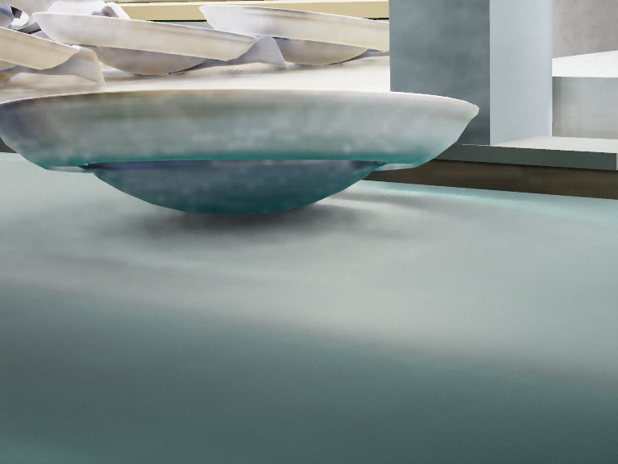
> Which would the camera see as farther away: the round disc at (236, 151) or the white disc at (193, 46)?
The white disc
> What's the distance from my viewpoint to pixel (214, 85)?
769mm
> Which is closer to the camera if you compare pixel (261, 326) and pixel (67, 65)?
Pixel (261, 326)
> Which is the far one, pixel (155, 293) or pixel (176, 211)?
Pixel (176, 211)
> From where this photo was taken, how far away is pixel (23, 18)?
974mm
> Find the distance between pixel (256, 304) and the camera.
298mm
